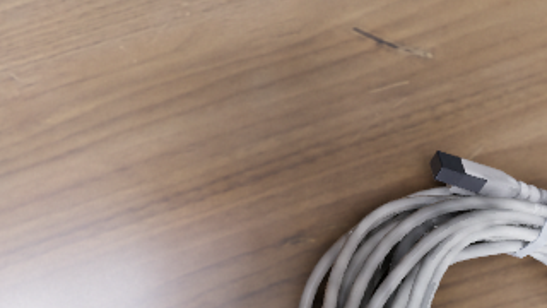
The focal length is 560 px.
From the viewpoint of this photo, the point at (221, 209) is 238mm away.
From the viewpoint of this photo, the point at (77, 293) is 221mm away.
From the viewpoint of this photo, the point at (423, 307) is 228mm away.
